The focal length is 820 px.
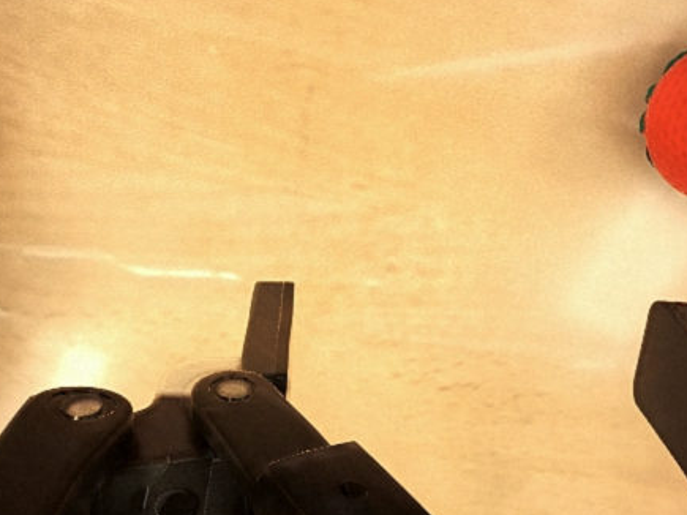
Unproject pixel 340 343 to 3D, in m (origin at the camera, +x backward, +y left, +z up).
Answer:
(-0.269, 0.001, -0.028)

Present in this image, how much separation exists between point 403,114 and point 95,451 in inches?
6.67

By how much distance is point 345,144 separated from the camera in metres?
0.246

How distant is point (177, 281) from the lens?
25.9 centimetres

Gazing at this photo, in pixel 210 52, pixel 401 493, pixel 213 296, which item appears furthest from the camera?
pixel 213 296

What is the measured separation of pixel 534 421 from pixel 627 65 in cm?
12.0

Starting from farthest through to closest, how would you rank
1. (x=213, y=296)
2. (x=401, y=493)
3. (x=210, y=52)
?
(x=213, y=296)
(x=210, y=52)
(x=401, y=493)

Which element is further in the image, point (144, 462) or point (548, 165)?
point (548, 165)

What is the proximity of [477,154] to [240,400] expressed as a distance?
160 mm

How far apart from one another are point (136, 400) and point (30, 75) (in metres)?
0.109

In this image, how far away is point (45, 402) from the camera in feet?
0.334

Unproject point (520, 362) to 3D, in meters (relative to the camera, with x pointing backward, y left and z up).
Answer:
(-0.275, -0.059, -0.035)

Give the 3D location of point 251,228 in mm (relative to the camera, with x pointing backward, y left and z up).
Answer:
(-254, 28, 9)

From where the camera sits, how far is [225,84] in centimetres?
23.9

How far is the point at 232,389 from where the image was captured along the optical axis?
4.30 inches

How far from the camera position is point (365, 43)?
0.776 ft

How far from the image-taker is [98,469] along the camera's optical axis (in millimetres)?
96

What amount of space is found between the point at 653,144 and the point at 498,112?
0.045m

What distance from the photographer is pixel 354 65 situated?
0.239 m

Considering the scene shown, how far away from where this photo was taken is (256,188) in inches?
9.83

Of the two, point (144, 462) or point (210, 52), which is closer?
point (144, 462)

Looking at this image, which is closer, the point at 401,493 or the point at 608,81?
the point at 401,493

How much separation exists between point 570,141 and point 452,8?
5.4 centimetres
